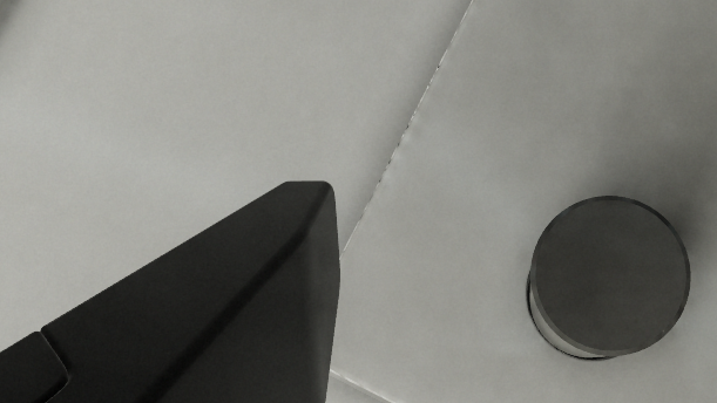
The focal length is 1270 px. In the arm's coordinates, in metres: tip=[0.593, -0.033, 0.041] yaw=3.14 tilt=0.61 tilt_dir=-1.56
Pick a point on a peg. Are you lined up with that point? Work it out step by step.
Peg: at (581, 299)
Going straight down, the gripper lands at: (611, 255)
Gap right in the picture ≈ -0.003 m
Gap up in the picture ≈ -0.004 m
Picture right, in the arm's axes = (cos(yaw), sin(yaw)) = (cos(3.14), sin(3.14)) = (-1.000, 0.002)
Picture up, in the arm's axes = (-sin(yaw), cos(yaw)) = (-0.002, -1.000)
Move = gap right × picture right + gap up × picture up = -0.003 × (-1.000, 0.002) + (-0.004) × (-0.002, -1.000) = (0.003, 0.004) m
Target = tip + move = (0.593, -0.033) + (0.003, 0.004) = (0.596, -0.029) m
Distance to move = √(0.003² + 0.004²) = 0.005 m
Lined up (within 0.02 m)? 0.005 < 0.02, so yes
